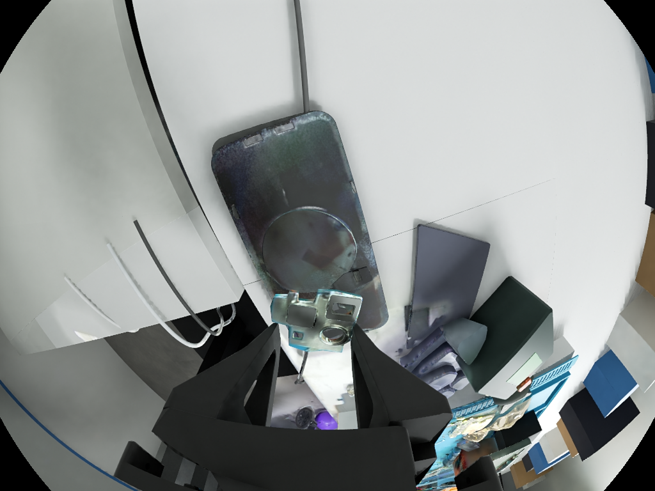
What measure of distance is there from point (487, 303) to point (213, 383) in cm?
20.8

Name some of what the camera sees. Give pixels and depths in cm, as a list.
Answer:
- flat grey rectangular slab [449, 282]: 17.4 cm
- small grey-green wedge [469, 347]: 16.2 cm
- dark phone back cover [290, 162]: 13.6 cm
- dark green box [492, 369]: 14.8 cm

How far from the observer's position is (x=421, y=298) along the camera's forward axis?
180 millimetres

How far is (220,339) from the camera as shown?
0.77m

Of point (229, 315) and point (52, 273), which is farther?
point (229, 315)

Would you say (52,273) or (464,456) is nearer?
(52,273)

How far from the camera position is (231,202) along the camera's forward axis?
14.3 cm

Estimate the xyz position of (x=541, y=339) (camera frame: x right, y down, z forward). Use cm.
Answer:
(16.3, 7.1, 13.7)

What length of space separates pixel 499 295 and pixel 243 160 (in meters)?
0.21

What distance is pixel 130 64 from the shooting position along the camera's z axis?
4.11 inches

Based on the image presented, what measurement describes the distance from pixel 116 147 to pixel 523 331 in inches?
12.58

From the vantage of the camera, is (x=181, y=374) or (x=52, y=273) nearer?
(x=52, y=273)

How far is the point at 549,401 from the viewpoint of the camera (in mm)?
226

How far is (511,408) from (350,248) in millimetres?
317

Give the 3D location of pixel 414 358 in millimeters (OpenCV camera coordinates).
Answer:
(76, 99, 199)

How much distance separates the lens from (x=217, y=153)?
131 mm

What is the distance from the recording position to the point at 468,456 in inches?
10.15

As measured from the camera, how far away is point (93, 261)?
16.7 cm
